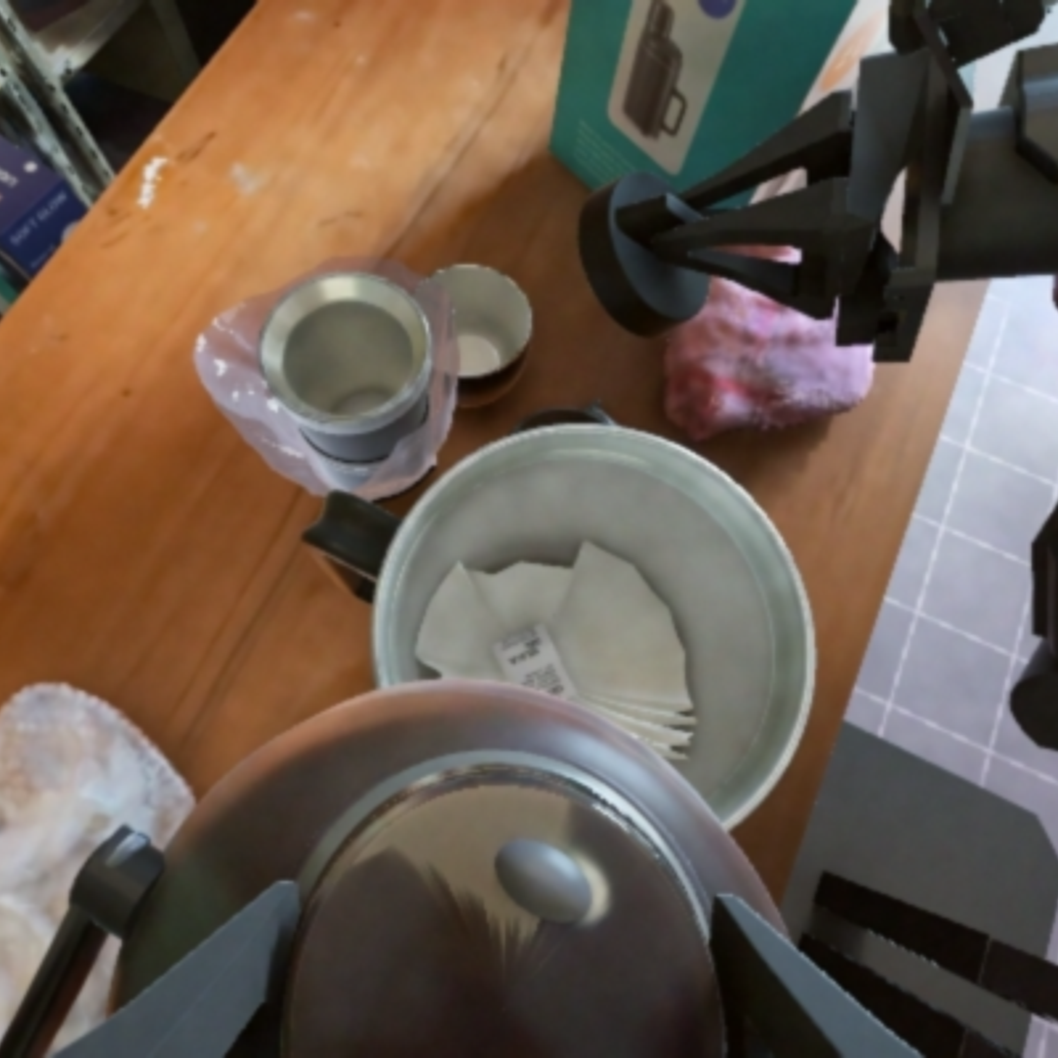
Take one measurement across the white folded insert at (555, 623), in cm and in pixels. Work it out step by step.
Actual size ≈ 11.7 cm
Edge pixels: (441, 583), (684, 669)
Size in pixels = √((684 − 441)² + (669 − 583)²) = 258 px
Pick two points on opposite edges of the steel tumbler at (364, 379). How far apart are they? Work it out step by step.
Actual size ≈ 10.6 cm
Edge pixels: (201, 335), (454, 404)
Size in pixels = √((454 − 201)² + (404 − 335)²) = 262 px
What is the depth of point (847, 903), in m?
0.968
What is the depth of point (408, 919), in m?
0.088
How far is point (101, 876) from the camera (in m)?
0.124
